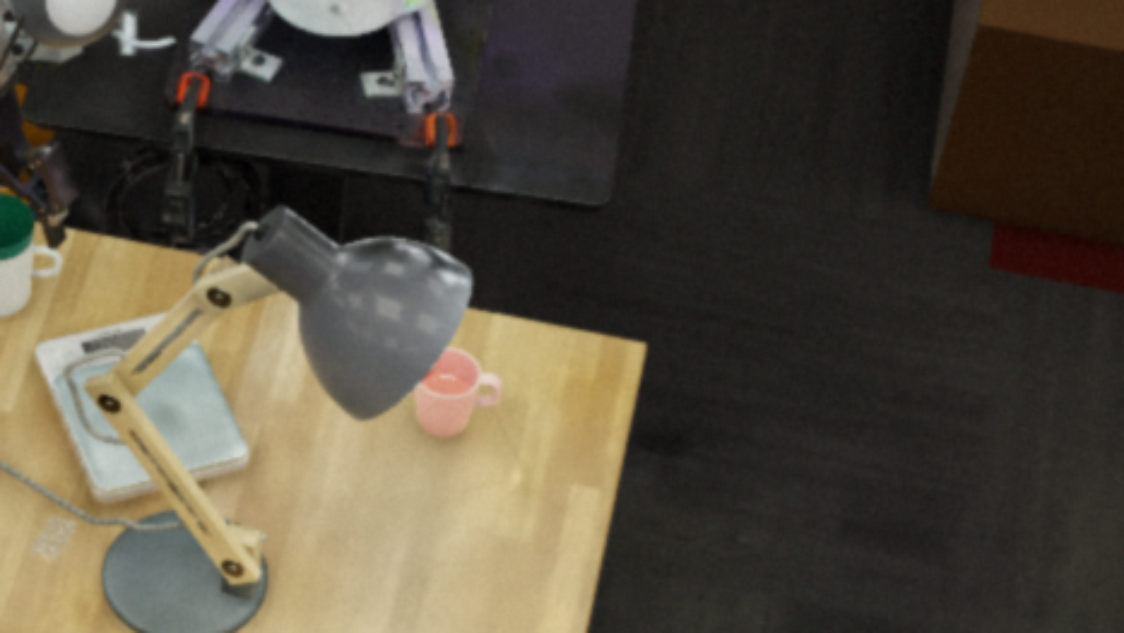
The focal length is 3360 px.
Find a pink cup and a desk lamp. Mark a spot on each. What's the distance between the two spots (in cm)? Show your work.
Pink cup: at (441, 388), depth ≈ 314.7 cm
Desk lamp: at (367, 318), depth ≈ 260.8 cm
Offset across the image ≈ 7.6 cm
Depth offset = 314.7 - 260.8 = 53.9 cm
Distance = √(offset across the image² + depth offset²) = √(7.6² + 53.9²) = 54.4 cm
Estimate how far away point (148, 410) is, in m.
3.118
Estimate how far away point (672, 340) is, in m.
4.223
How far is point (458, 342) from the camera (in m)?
3.230
